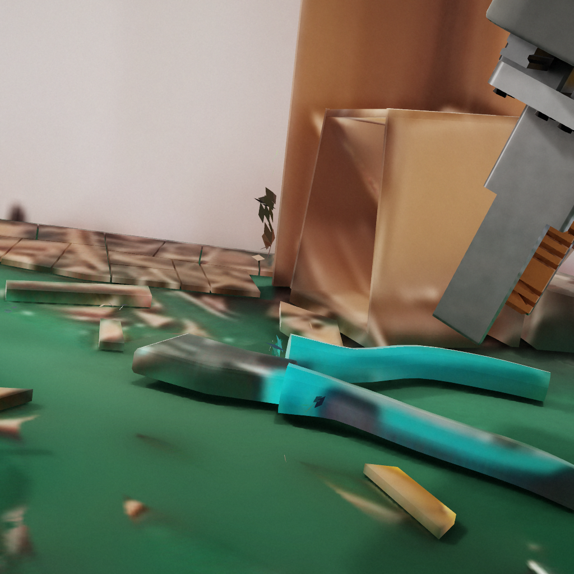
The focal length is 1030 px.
1. Quick one: depth of the yellow-tan block seen at (415, 496)? Answer in a sentence.
The yellow-tan block seen at (415, 496) sits 0.289 meters from the camera.
2. how much further is point (288, 212) than point (383, 178) from the cam
Answer in a sentence.
Relative to the camera, point (288, 212) is deeper than point (383, 178) by 0.097 meters.
3. depth of point (100, 369)
Answer in a sentence.
Point (100, 369) is at a depth of 0.360 meters.
4. How far is point (456, 53) from me, looking through this camera? Answer in a sentence.
Measured from the camera, point (456, 53) is 0.488 meters away.
5. From the yellow-tan block seen at (415, 496), how far is point (456, 53)? Answer in a sentence.
The real-world distance between the yellow-tan block seen at (415, 496) and point (456, 53) is approximately 0.265 meters.
6. What distance separates point (122, 445) from the camera? Answer in a sentence.
The estimated depth of point (122, 445) from the camera is 0.300 meters.
